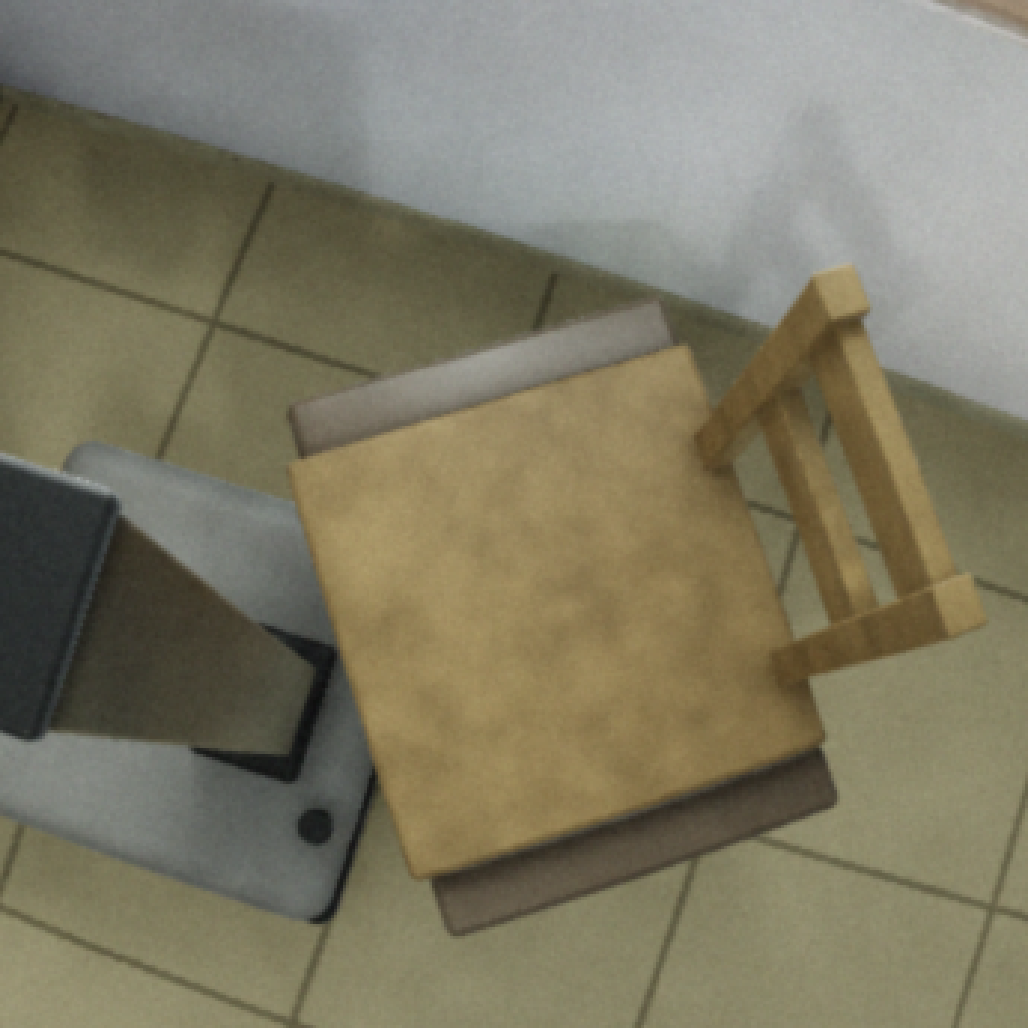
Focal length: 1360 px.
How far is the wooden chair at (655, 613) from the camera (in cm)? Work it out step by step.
Actual size ≈ 51.9 cm
Edge pixels: (563, 322), (729, 846)
Size in the image = √((729 − 563)² + (846 − 322)²) = 550 px
Depth = focal length × actual size ÷ size in the image = 1360 × 51.9 ÷ 550 = 128.3 cm
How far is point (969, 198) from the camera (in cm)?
130.2
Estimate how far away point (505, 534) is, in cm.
123.0
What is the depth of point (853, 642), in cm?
96.4
